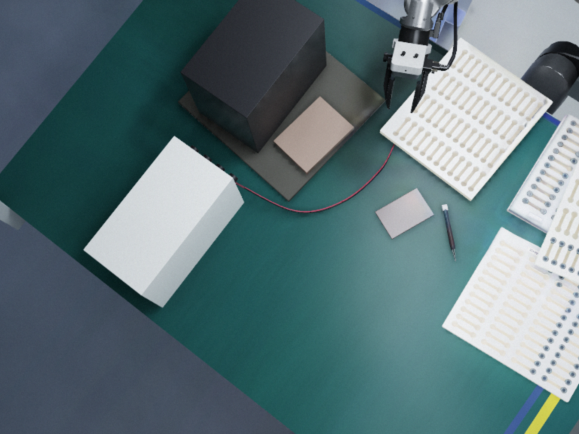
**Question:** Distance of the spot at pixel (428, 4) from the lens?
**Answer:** 4.2 feet.

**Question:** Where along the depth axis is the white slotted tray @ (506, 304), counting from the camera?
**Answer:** 4.8 feet.

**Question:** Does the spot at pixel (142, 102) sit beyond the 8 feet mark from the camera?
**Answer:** no

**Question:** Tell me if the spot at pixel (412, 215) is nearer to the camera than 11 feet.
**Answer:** yes

